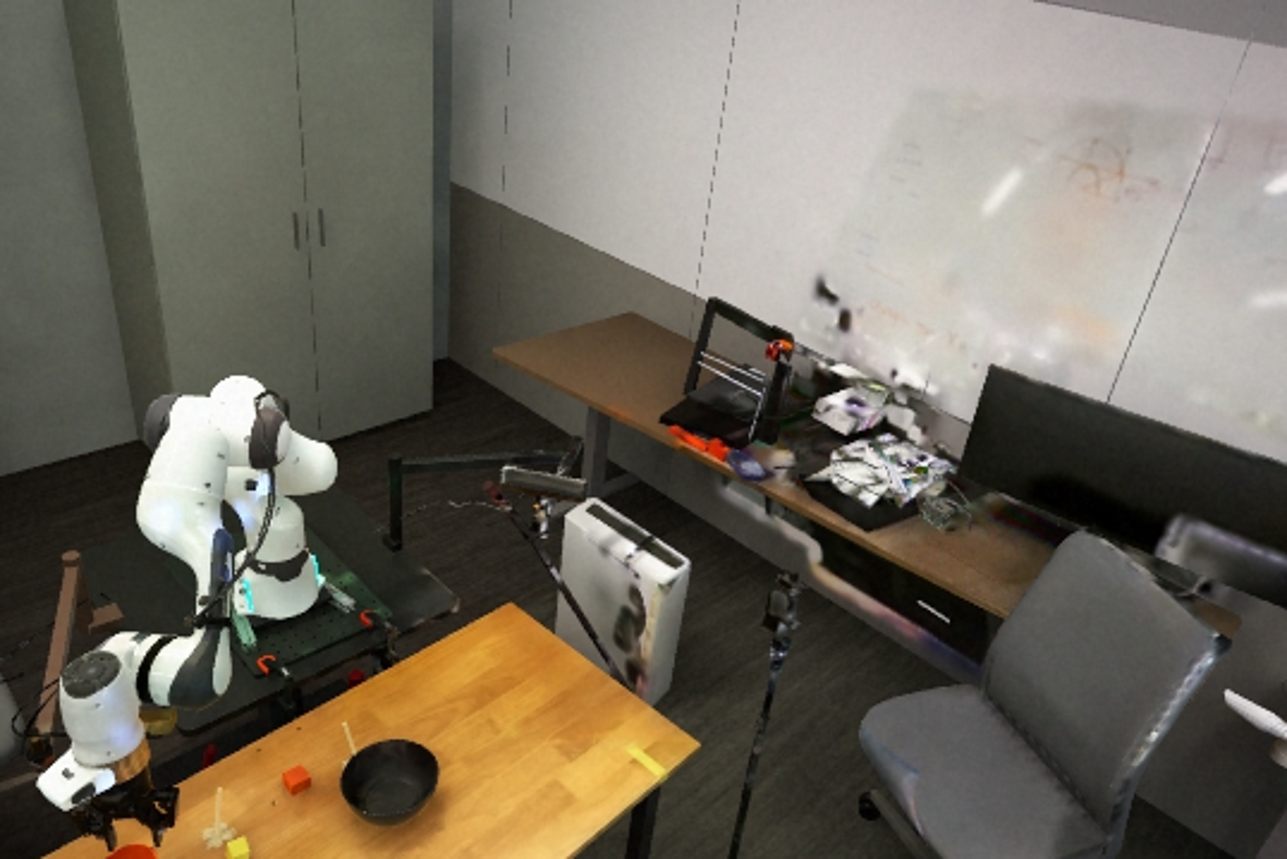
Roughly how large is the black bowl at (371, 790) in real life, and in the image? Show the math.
Real size ≈ 17.4 cm
Edge pixels: (355, 815), (424, 746)
Size in the image = √((424 − 355)² + (815 − 746)²) = 98 px
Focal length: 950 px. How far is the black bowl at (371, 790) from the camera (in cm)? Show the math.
Depth = focal length × real size ÷ size in the image = 950 × 17.4 ÷ 98 = 168.7 cm
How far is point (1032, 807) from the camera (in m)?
2.175
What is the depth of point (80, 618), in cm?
185.2
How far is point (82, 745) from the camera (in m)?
1.269
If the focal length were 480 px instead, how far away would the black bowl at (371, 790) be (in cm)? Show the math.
Depth = focal length × real size ÷ size in the image = 480 × 17.4 ÷ 98 = 85.2 cm
